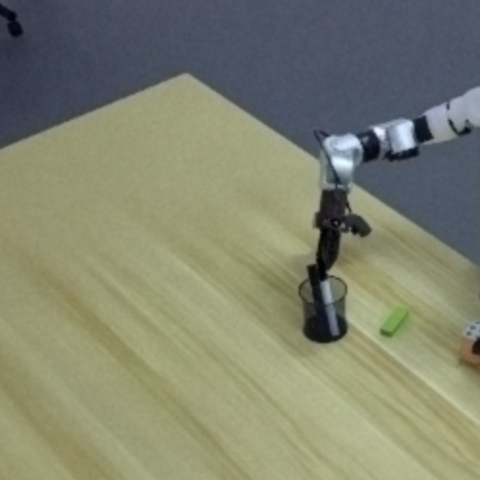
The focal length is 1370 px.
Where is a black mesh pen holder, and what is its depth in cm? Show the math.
Position in the image: (328, 317)
Edge pixels: (302, 310), (344, 308)
Size in the image = √((344 - 302)² + (310 - 308)²) = 42 px
Actual size ≈ 7.5 cm
Distance = focal length · actual size / size in the image = 1370 · 7.5 / 42 = 244.6 cm
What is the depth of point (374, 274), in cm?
261.8
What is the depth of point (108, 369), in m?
2.43
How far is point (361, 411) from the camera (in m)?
2.34
